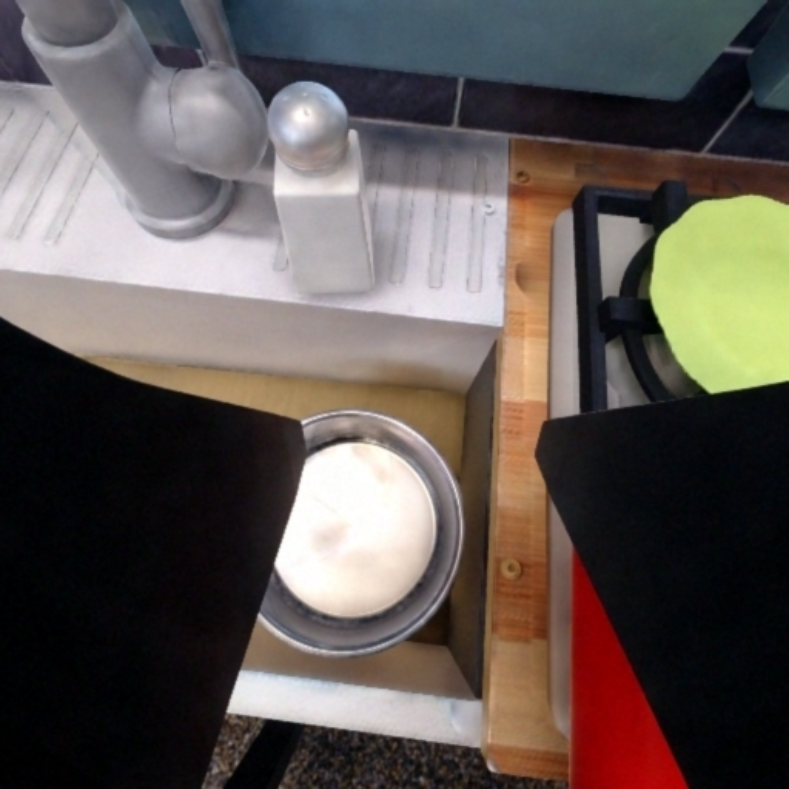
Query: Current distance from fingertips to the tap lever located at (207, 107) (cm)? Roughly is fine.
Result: approx. 14 centimeters
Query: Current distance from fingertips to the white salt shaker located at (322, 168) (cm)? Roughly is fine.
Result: approx. 9 centimeters
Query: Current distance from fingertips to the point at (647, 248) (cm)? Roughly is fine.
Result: approx. 14 centimeters
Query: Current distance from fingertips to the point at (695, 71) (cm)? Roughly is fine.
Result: approx. 18 centimeters
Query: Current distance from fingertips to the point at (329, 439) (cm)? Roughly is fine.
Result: approx. 11 centimeters
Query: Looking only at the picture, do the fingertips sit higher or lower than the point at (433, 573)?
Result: higher
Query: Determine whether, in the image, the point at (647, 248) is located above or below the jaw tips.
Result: above
